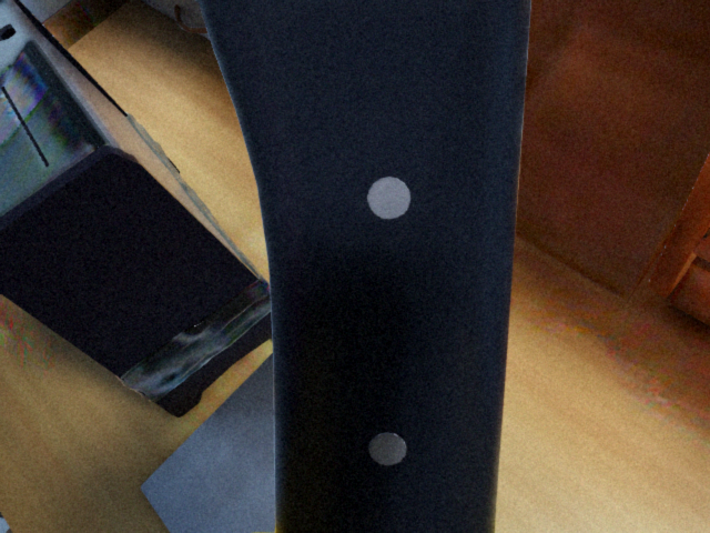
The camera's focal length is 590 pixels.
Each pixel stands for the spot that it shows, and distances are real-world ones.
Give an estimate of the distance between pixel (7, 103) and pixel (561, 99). Around 317 mm.
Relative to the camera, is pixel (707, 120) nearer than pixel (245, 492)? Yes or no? Yes.
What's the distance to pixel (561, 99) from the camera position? Around 378 mm.
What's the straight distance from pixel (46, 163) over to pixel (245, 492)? Around 237 mm.
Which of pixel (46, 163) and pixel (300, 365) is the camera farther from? Pixel (46, 163).
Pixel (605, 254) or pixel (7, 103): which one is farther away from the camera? Pixel (605, 254).
